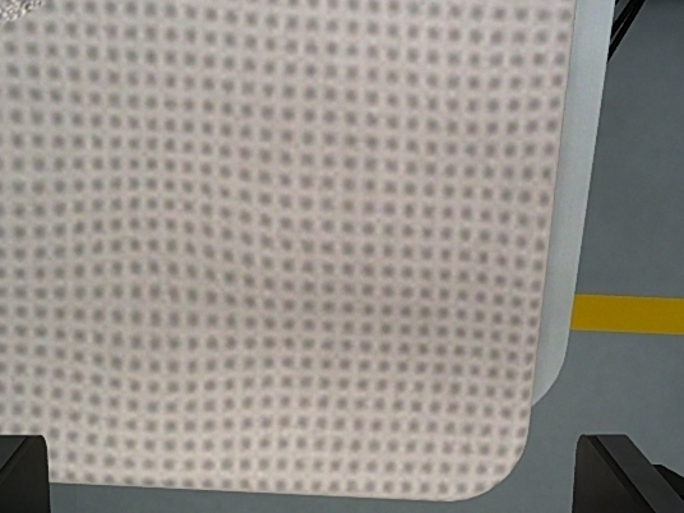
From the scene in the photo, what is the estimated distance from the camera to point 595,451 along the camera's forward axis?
136mm

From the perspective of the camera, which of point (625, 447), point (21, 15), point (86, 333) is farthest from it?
point (86, 333)

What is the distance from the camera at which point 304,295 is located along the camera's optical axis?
367mm

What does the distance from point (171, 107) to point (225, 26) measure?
3.8 centimetres

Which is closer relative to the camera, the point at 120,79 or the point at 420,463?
the point at 120,79

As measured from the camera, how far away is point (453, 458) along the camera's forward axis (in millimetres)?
382

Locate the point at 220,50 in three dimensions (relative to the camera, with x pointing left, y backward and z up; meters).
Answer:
(0.047, -0.346, 0.080)

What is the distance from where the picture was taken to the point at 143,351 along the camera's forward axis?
371 millimetres

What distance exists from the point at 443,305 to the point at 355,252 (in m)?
0.043

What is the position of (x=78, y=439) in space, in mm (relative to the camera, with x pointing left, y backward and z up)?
(111, -379, -77)

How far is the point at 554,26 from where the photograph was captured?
34.5cm

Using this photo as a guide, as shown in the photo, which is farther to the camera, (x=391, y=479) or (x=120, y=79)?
(x=391, y=479)

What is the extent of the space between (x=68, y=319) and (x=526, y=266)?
18.9cm

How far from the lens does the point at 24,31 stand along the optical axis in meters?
0.343

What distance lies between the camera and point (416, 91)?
0.350 m

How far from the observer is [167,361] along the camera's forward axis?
0.372 m

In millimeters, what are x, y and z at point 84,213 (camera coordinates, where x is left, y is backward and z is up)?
(103, -359, 17)

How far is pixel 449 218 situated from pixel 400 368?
0.066 m

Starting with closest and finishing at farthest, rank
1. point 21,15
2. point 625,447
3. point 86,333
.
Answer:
point 625,447 < point 21,15 < point 86,333

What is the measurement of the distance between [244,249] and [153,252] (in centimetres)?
3.7

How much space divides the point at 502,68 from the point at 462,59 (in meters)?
0.016

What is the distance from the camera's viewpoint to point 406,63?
34.7 cm
